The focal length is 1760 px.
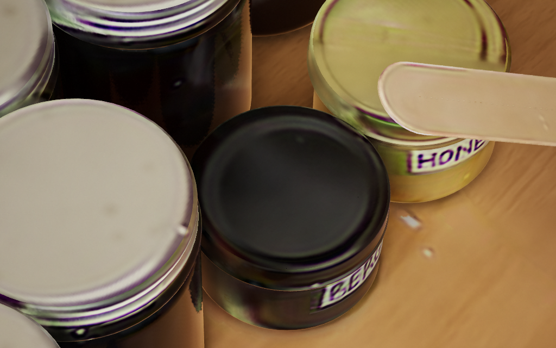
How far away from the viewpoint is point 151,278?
1.612 ft

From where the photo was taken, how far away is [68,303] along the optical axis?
48.6cm

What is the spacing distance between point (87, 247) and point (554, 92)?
160 mm

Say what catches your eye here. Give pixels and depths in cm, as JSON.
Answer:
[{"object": "wooden spatula", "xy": [424, 88], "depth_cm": 53.3}]

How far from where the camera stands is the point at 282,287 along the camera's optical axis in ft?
1.842

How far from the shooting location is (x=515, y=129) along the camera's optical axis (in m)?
0.540

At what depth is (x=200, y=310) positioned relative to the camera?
544mm

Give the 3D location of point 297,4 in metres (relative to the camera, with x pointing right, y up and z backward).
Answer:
(0.007, 0.062, -0.648)

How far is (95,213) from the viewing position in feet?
1.651

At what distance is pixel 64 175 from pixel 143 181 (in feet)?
0.075

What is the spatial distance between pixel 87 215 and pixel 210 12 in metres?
0.091

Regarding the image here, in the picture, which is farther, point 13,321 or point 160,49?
point 160,49

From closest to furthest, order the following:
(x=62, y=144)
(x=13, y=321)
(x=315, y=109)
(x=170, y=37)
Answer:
(x=13, y=321), (x=62, y=144), (x=170, y=37), (x=315, y=109)

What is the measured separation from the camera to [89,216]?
1.649 feet

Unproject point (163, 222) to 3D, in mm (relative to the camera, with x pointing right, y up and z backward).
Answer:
(-33, -14, -502)

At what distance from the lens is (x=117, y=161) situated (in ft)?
1.686

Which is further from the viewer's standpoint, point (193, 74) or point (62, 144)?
point (193, 74)

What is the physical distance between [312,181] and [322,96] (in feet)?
0.115
